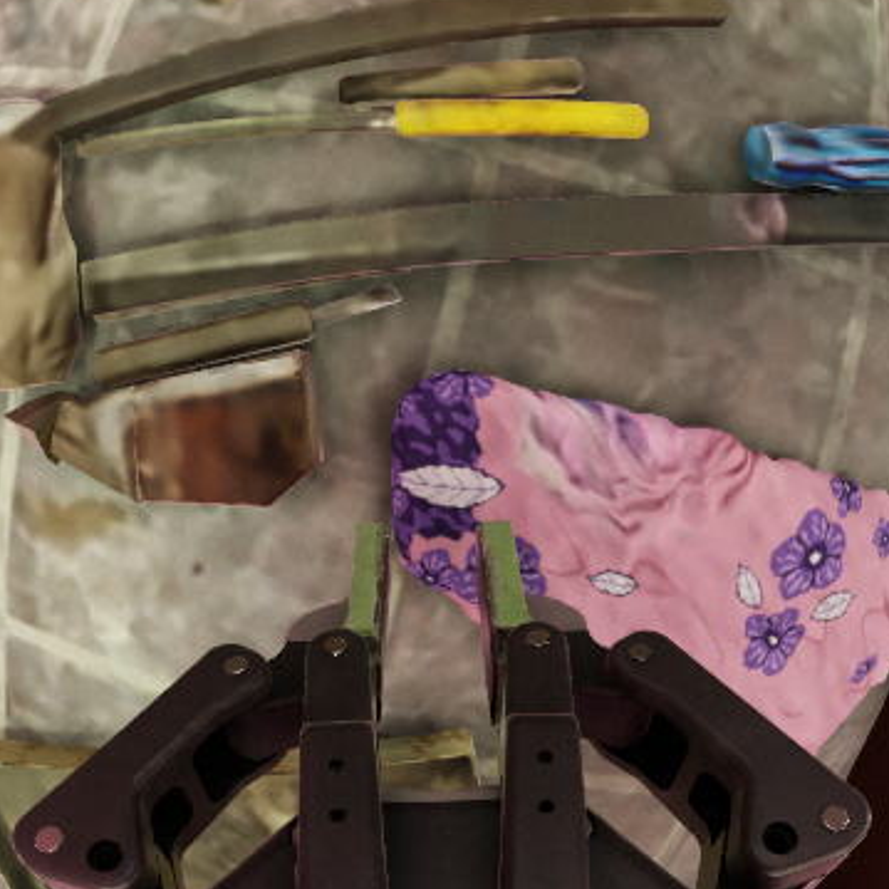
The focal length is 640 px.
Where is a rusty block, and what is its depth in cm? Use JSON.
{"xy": [258, 419], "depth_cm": 17.1}
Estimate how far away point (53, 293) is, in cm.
16.7
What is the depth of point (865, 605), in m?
0.172
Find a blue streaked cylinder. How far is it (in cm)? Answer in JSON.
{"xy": [778, 154], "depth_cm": 15.9}
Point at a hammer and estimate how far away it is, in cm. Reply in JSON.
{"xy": [43, 345], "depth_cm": 16.4}
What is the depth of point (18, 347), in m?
0.160
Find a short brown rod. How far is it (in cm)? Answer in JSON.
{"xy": [422, 80], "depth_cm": 17.4}
